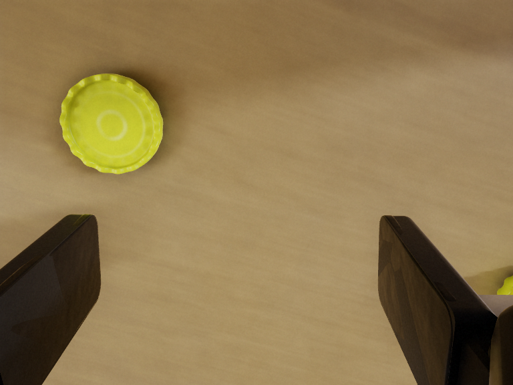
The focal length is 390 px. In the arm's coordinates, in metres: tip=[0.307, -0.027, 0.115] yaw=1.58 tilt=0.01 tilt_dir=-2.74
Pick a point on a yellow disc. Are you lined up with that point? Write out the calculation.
Yellow disc: pixel (109, 126)
Spot straight below the gripper: (246, 190)
Gap right in the image ≈ -0.044 m
Gap up in the image ≈ 0.023 m
Image right, in the arm's axes = (cos(yaw), sin(yaw)) = (cos(1.58), sin(1.58)) = (-0.009, 1.000)
Image up, in the arm's axes = (-sin(yaw), cos(yaw)) = (-1.000, -0.009)
Move = gap right * image right + gap up * image up = -0.044 * (-0.009, 1.000) + 0.023 * (-1.000, -0.009) = (-0.023, -0.044) m
New position = tip + move = (0.307, -0.027) + (-0.023, -0.044) = (0.284, -0.071) m
Distance to move = sqrt((-0.023)^2 + (-0.044)^2) = 0.050 m
Lined up (within 0.02 m)? 0.050 >= 0.02, so no
